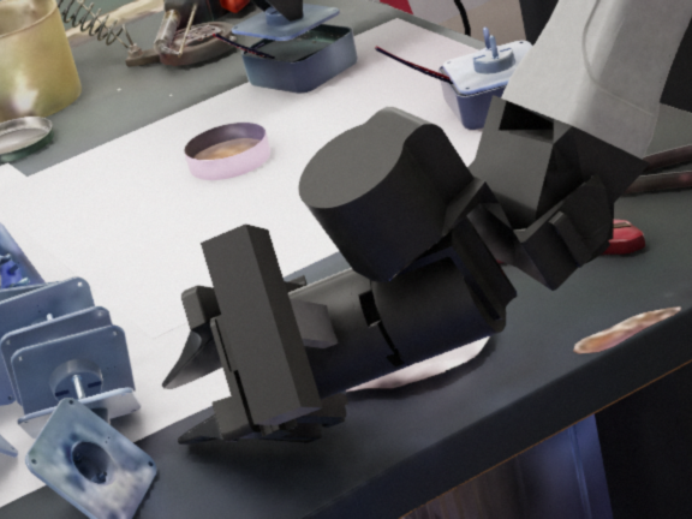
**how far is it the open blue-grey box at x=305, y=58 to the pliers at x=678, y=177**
I'd say 0.37 m.

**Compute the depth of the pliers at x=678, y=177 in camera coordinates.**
Somewhere near 1.21 m.

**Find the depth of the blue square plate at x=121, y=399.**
I'd say 1.07 m.

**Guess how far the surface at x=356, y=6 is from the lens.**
Roughly 1.63 m from the viewpoint.

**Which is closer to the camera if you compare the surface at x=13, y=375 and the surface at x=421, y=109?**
the surface at x=13, y=375

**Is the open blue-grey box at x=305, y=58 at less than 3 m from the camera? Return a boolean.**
True

